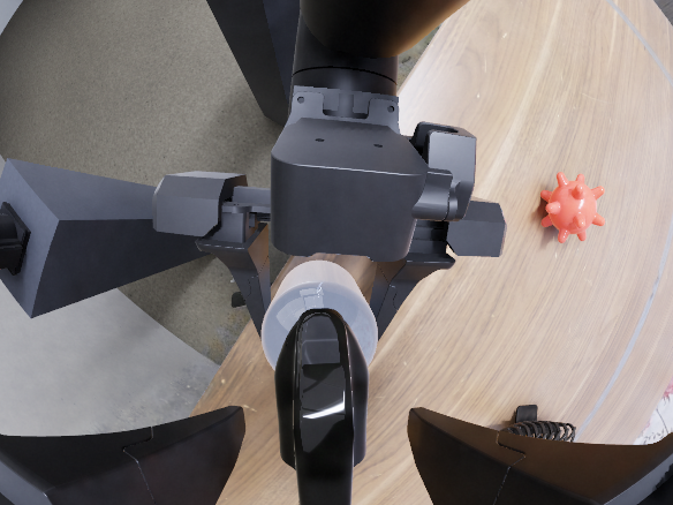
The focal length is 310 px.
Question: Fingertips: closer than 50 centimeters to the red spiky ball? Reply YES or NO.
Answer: YES.

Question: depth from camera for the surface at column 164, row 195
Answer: 13.6 centimeters.

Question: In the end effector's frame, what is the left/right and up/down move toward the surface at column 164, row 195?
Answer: 7.9 centimeters to the left and 7.4 centimeters up.

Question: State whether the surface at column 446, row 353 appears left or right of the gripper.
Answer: Right.

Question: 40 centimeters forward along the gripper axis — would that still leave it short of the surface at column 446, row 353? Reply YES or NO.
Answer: NO.

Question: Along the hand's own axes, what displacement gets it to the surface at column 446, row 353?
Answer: 10.7 centimeters to the right, 6.1 centimeters down and 17.1 centimeters forward.

